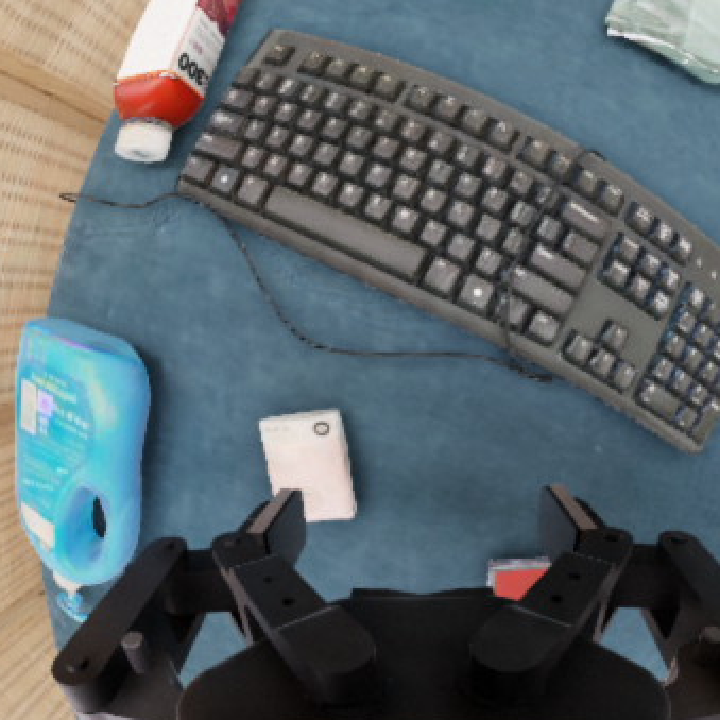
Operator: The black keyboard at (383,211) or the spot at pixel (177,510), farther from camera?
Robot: spot at pixel (177,510)
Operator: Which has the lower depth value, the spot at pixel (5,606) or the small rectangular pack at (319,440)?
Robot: small rectangular pack at (319,440)
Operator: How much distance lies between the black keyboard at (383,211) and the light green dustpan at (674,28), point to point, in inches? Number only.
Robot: 11.6
